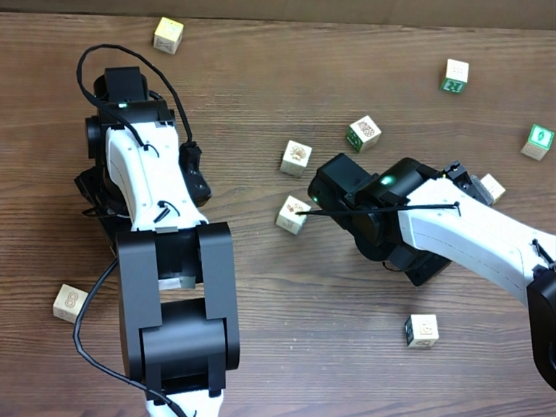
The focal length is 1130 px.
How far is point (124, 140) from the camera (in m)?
1.019
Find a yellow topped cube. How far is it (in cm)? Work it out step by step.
Position in the image: (169, 31)
Edge pixels: (162, 50), (173, 21)
Apparent size = √((173 - 162)² + (50 - 21)²) = 31 px
Actual size ≈ 4.1 cm
Depth = focal length × actual size / apparent size = 1130 × 4.1 / 31 = 149.5 cm
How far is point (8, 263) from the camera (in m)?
1.310
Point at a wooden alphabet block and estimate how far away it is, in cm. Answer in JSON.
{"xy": [421, 334], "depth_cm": 132.3}
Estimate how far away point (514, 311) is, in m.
1.391
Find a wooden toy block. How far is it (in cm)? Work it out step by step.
Position in the image: (536, 143)
Edge pixels: (530, 156), (543, 128)
Apparent size = √((543 - 530)² + (156 - 128)²) = 31 px
Actual size ≈ 4.1 cm
Depth = focal length × actual size / apparent size = 1130 × 4.1 / 31 = 149.5 cm
